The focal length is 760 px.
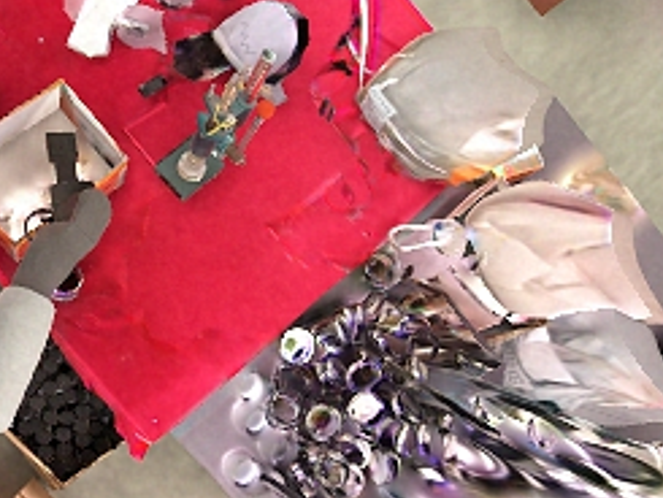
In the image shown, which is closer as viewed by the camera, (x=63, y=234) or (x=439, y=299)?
(x=63, y=234)

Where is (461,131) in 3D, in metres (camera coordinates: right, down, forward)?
(0.290, -0.261, 1.830)

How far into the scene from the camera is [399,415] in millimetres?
1509

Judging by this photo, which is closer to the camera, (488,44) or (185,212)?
(185,212)

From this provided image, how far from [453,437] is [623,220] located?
0.747 m

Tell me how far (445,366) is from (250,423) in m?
0.431

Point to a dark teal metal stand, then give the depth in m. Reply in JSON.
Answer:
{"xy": [201, 158], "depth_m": 1.551}

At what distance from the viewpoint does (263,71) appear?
4.676ft

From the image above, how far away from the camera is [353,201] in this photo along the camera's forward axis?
1790 millimetres

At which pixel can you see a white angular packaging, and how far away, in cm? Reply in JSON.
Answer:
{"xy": [98, 1], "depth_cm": 167.8}

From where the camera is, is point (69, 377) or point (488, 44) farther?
point (488, 44)

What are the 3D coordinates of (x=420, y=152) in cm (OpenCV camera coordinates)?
(19.6, -21.0, 179.1)

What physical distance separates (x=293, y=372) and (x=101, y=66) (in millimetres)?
774

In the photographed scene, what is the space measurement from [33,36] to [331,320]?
86.8 centimetres

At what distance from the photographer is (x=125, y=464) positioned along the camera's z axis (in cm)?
206.4

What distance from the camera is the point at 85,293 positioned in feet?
4.883

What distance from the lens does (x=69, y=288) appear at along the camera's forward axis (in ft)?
4.855

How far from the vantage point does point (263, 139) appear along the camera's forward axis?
1754mm

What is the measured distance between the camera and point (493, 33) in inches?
78.94
